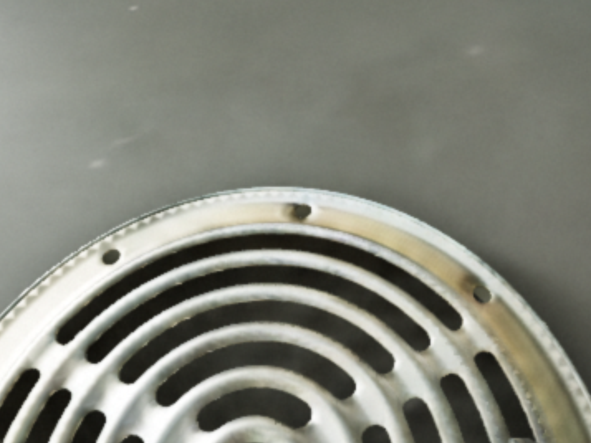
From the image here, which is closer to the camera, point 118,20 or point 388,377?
point 388,377

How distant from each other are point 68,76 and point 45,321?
0.360ft

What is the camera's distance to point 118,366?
106 millimetres

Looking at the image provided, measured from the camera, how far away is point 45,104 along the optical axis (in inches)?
7.25

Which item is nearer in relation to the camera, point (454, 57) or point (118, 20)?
point (454, 57)

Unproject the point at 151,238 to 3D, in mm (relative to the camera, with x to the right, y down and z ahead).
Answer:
(-37, 4, 131)

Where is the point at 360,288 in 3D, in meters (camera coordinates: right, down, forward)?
(0.019, 0.019, 0.138)

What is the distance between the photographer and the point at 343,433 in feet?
0.306

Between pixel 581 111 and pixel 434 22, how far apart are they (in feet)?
0.226

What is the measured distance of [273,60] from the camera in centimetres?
19.1

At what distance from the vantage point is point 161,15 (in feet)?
0.690

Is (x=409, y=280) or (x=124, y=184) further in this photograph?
(x=124, y=184)

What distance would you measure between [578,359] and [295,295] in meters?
0.077

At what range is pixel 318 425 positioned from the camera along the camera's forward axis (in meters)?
0.095

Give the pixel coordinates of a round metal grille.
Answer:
(434,261)

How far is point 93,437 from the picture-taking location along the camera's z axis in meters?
0.122

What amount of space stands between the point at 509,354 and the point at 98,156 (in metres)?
0.138

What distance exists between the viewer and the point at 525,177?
155 mm
